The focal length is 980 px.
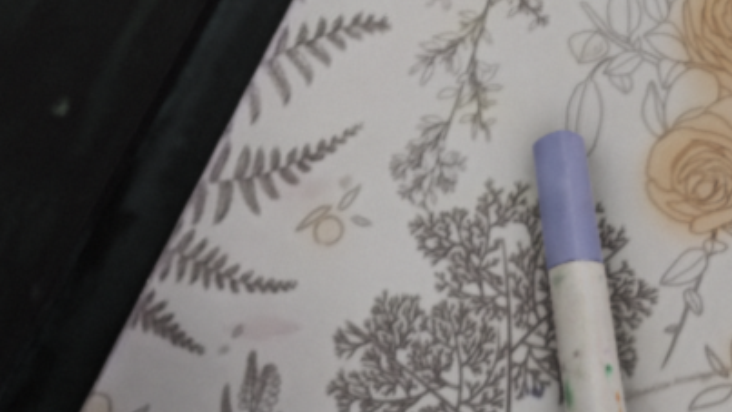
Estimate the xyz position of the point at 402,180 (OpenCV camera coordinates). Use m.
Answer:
(0.009, -0.006, 0.243)

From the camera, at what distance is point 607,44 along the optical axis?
24.1 centimetres

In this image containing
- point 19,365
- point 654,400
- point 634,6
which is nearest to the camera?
point 654,400

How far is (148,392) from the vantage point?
0.798ft

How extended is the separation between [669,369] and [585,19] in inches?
3.42

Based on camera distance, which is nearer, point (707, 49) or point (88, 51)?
point (707, 49)

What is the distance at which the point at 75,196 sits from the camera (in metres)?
0.264

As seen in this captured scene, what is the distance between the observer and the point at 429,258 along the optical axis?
0.778ft

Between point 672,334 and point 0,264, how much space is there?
17.2cm

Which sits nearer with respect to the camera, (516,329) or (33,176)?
(516,329)

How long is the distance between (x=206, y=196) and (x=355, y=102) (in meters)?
0.045

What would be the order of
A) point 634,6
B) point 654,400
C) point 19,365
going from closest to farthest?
1. point 654,400
2. point 634,6
3. point 19,365

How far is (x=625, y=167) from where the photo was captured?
0.233 m

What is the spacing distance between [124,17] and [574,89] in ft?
0.416

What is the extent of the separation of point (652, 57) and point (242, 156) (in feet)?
0.345

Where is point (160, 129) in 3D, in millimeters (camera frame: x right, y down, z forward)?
(-57, -21, 274)

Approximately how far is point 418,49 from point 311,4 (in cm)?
3.3

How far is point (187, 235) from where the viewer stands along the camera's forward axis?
9.91 inches

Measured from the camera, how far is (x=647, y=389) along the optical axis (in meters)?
0.220

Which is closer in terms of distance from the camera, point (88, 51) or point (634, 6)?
point (634, 6)

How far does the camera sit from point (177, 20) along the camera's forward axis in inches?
10.69

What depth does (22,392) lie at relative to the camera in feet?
0.860

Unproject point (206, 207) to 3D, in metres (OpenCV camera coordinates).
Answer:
(-0.041, 0.000, 0.253)
